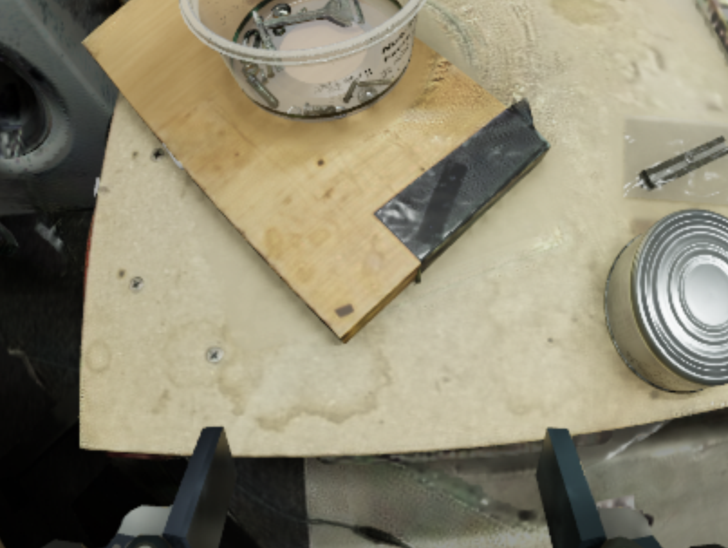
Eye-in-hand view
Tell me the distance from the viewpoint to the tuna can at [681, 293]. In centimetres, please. 20.0 centimetres
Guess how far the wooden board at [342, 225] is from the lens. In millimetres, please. 233 millimetres
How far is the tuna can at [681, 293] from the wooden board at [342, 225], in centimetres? 15.7 centimetres
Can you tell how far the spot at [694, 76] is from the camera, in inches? 10.6 inches
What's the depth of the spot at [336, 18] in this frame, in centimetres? 26.0 centimetres
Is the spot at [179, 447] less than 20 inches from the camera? Yes
